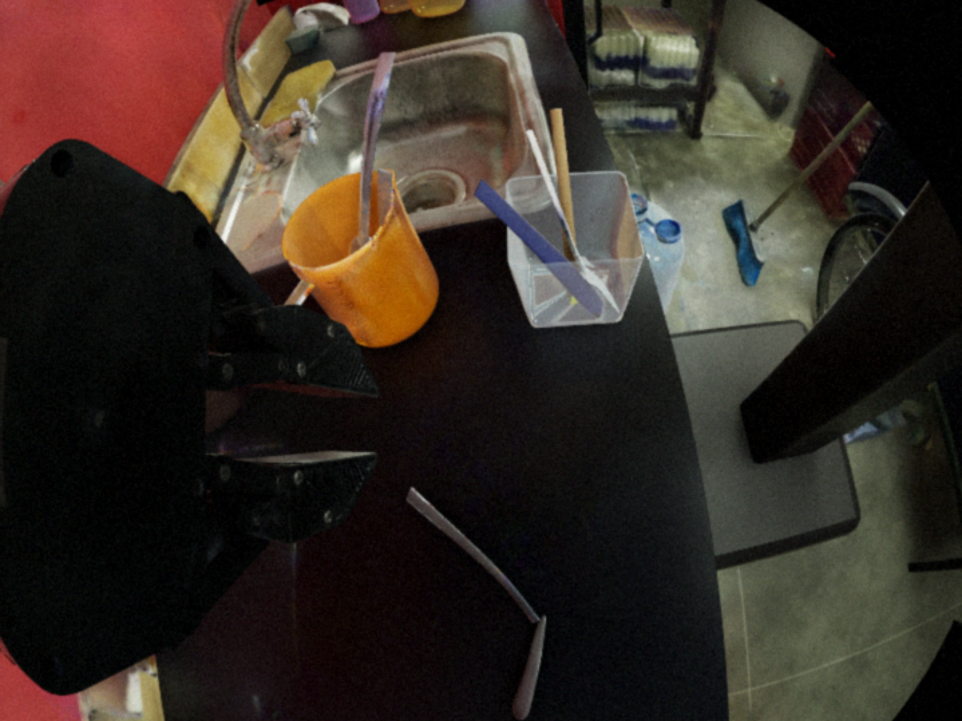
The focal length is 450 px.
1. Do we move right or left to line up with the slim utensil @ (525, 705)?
I'm going with right.
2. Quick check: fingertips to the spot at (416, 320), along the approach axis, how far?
That'd be 11.0 cm.
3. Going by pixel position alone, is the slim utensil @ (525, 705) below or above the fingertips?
In the image, the slim utensil @ (525, 705) is below the fingertips.
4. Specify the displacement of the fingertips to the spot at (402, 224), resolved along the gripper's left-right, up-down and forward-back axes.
To get to the spot at (402, 224): 0.1 cm right, 12.2 cm up and 5.3 cm forward.
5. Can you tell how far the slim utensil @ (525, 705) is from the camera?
The depth is 22.1 cm.
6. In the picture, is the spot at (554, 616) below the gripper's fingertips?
Yes.
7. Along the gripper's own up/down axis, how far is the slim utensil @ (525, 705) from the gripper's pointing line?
Offset is 16.2 cm down.
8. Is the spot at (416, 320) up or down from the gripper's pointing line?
In the gripper's frame, the vertical direction toward the spot at (416, 320) is up.
